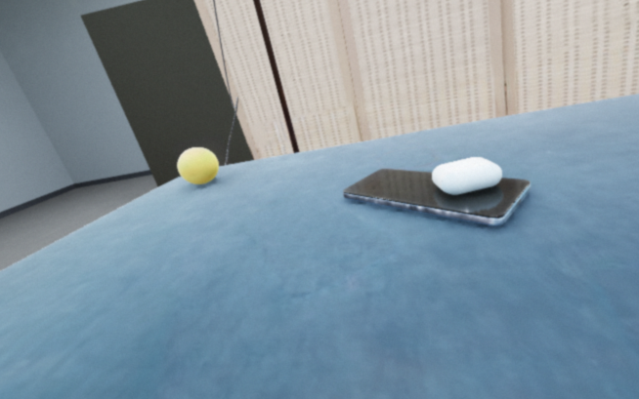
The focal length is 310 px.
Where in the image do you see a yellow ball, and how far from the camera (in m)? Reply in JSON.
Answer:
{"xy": [195, 166], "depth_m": 0.512}

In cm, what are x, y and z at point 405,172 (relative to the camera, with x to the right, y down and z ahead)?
(9.9, -3.5, 33.5)

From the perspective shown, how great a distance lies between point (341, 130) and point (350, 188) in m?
0.89

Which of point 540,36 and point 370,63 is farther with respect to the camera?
point 370,63

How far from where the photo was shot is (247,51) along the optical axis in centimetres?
116.0

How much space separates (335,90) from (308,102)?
121 mm

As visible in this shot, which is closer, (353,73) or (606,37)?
(606,37)

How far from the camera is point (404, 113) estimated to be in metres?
1.05

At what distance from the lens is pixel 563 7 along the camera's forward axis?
2.451 feet

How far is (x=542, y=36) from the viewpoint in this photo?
0.80m

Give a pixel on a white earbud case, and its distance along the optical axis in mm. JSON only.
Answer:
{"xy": [447, 177], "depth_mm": 249}

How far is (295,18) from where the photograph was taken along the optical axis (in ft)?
3.44

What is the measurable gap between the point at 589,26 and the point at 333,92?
768 millimetres

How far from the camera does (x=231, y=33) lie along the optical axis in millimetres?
1149

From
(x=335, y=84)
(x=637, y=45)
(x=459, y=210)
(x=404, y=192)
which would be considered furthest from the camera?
(x=335, y=84)

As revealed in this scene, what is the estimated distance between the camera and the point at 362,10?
0.96m

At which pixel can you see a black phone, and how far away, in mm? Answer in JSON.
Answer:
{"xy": [412, 183], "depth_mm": 300}

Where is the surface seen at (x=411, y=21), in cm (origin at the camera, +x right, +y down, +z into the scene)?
(29.7, -57.2, 92.1)

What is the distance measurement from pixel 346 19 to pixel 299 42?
0.19m

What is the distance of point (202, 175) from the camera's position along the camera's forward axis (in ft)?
1.71
